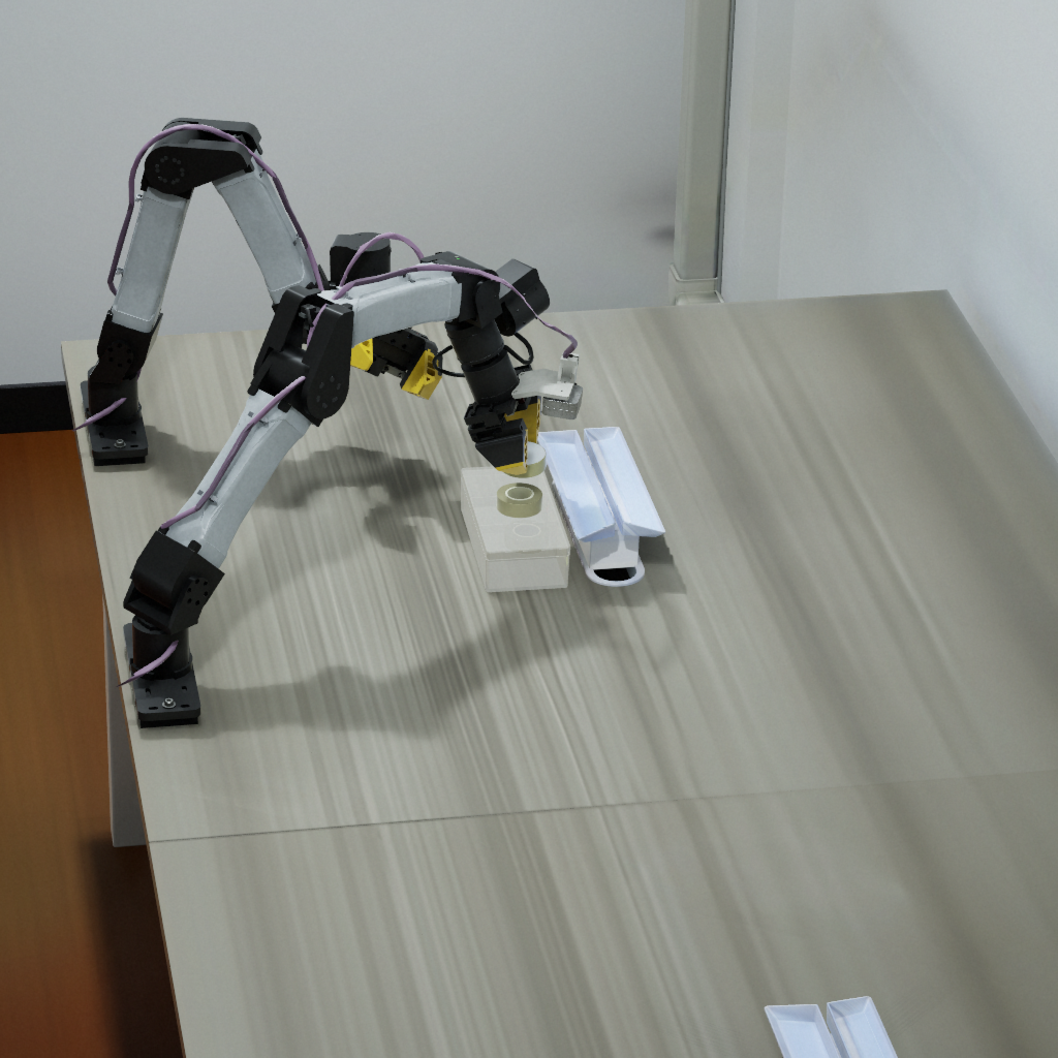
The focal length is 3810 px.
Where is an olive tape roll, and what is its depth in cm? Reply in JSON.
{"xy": [529, 501], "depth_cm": 450.1}
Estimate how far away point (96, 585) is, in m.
5.948
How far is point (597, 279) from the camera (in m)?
6.461
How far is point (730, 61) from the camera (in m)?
6.235
